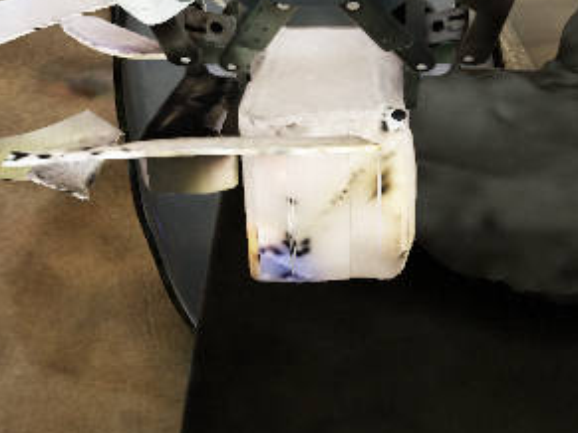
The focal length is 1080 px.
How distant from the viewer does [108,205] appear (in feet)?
5.022

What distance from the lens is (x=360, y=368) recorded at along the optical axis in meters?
0.617

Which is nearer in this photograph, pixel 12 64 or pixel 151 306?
pixel 151 306

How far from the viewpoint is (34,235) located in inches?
58.38

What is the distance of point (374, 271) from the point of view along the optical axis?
475 mm

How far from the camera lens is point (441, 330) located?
638 millimetres

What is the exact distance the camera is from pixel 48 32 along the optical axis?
1.943m

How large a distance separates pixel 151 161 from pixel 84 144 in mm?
78

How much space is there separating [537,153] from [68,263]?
931 millimetres

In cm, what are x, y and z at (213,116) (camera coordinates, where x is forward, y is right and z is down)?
(45.6, -3.2, -4.3)

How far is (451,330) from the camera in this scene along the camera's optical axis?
638 millimetres

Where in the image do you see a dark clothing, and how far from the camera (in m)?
[539,193], 0.603 m

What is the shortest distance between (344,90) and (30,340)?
0.955 m

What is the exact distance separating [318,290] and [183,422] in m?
0.123

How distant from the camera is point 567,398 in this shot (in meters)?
0.596

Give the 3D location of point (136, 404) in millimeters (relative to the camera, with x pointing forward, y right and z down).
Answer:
(1234, -177, 217)

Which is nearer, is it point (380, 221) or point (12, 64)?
point (380, 221)
